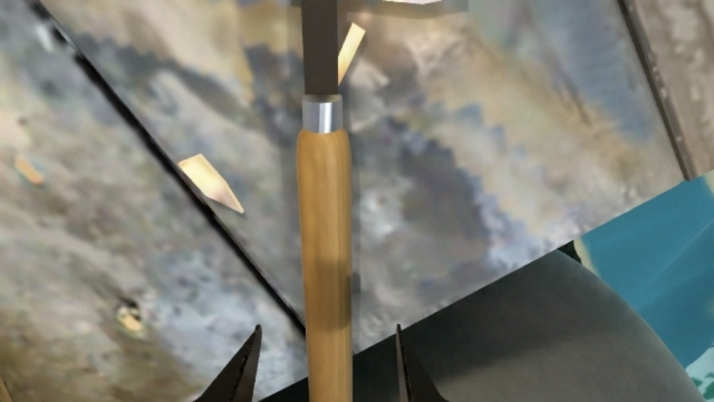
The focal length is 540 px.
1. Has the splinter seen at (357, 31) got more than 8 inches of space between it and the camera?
no
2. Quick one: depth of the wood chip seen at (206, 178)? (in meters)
It's 0.128 meters away.
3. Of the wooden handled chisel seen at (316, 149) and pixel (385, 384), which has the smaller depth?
Closer: the wooden handled chisel seen at (316, 149)
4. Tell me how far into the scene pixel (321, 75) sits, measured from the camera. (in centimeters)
Looks like 11.2 centimeters.
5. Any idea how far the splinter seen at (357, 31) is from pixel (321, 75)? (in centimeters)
roughly 1.2 centimeters
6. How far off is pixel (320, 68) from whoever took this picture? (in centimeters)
11.1 centimeters, roughly.
